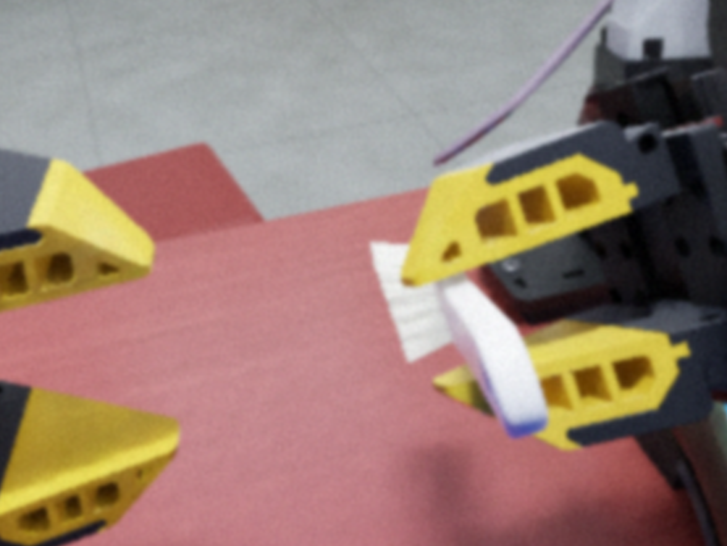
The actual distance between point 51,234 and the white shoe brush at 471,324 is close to 12cm.
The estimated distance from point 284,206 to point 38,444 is 181cm.
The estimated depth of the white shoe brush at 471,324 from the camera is 21cm.
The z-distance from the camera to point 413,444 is 51cm.
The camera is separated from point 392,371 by 56cm.
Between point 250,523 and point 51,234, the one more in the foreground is point 51,234.
